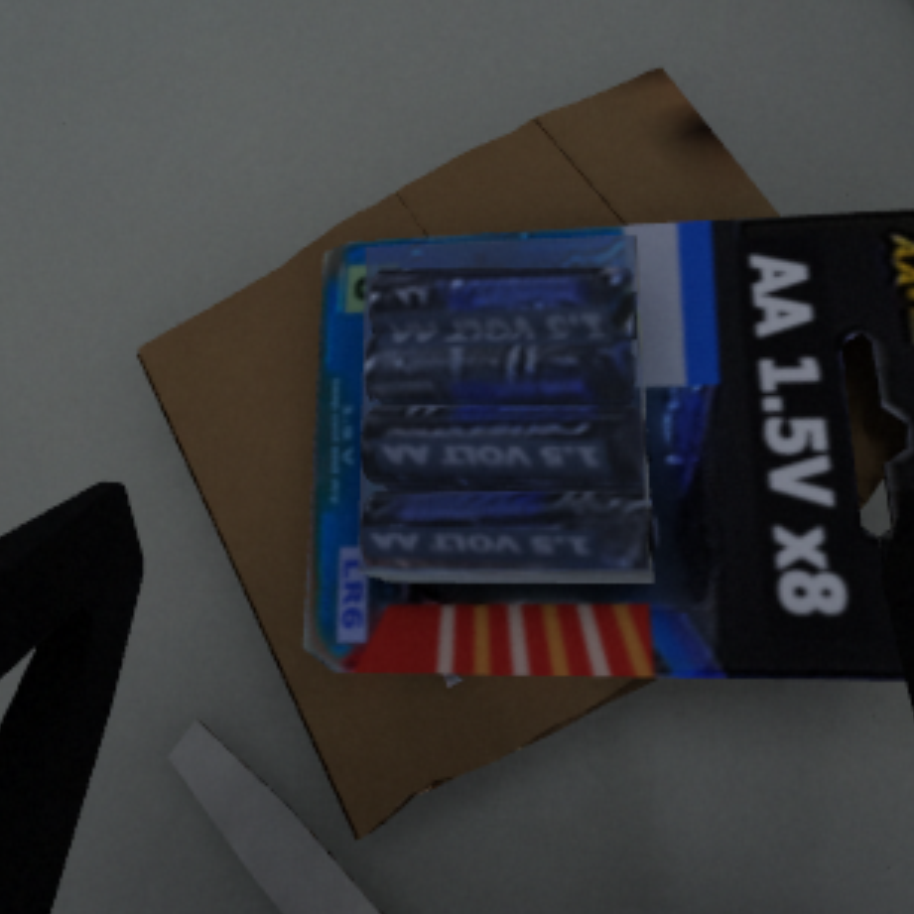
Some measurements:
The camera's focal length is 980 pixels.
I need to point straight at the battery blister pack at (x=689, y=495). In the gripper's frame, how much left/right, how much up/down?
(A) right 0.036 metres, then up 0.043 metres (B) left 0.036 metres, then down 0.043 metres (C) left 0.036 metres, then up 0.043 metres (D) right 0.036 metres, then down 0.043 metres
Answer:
D
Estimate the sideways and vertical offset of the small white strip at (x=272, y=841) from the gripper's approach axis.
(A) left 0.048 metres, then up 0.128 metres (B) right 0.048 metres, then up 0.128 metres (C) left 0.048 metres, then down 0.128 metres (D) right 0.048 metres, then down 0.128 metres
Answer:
C
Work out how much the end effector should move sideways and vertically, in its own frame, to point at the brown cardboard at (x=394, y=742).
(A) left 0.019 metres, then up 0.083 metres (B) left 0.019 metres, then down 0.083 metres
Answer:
B
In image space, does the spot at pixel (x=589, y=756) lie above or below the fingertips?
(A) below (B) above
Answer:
A
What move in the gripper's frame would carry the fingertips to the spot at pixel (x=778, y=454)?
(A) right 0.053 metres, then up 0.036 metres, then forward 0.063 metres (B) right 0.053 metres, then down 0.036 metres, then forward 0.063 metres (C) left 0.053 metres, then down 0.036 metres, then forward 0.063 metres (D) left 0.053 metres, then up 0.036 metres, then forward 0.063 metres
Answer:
B
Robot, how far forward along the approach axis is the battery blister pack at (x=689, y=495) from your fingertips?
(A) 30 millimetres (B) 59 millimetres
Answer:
B
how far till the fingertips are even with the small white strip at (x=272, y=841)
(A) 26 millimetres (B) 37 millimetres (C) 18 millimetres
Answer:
B
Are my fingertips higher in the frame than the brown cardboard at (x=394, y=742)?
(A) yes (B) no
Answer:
A
